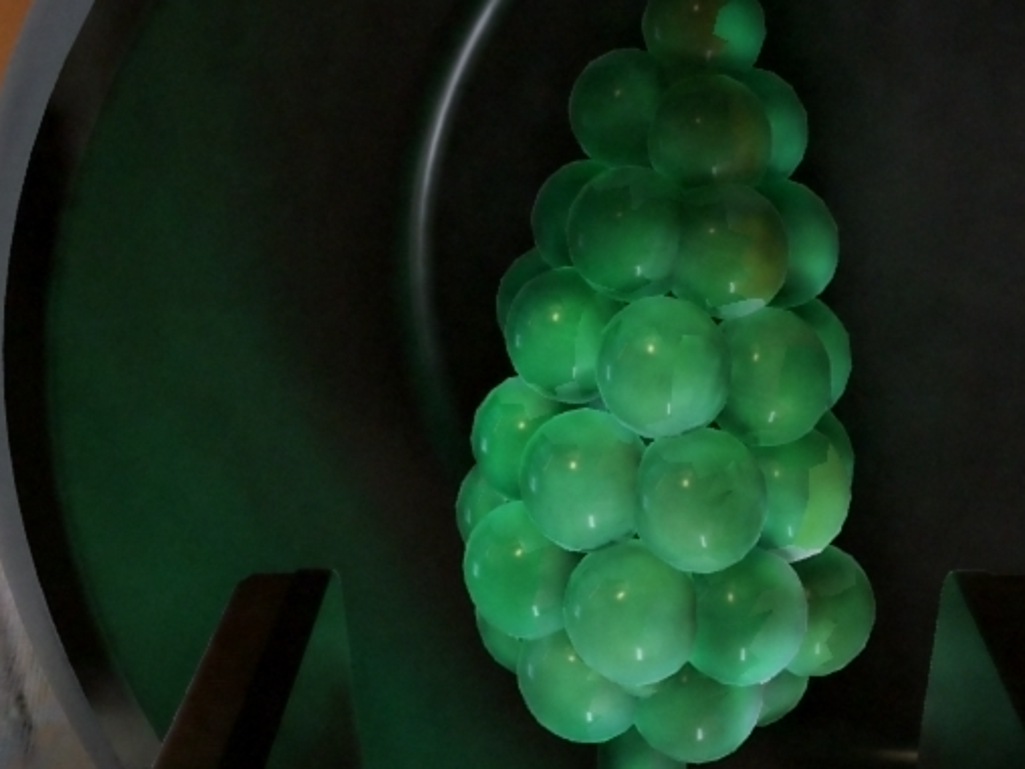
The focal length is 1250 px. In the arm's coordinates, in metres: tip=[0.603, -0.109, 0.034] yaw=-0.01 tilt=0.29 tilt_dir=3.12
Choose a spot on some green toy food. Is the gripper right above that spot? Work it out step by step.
Green toy food: at (691, 432)
Going straight down, the gripper lands at: (686, 542)
Error right in the image ≈ -0.001 m
Error up in the image ≈ 0.008 m
Image right, in the arm's axes = (cos(yaw), sin(yaw)) = (cos(-0.01), sin(-0.01)) = (1.000, -0.010)
Image up, in the arm's axes = (-sin(yaw), cos(yaw)) = (0.010, 1.000)
Move = error right · image right + error up · image up = -0.001 · (1.000, -0.010) + 0.008 · (0.010, 1.000) = (-0.001, 0.008) m
New position = tip + move = (0.603, -0.109) + (-0.001, 0.008) = (0.602, -0.101) m
Length of the move = √((-0.001)² + 0.008²) = 0.008 m
Lined up (within 0.02 m)? 0.008 < 0.02, so yes
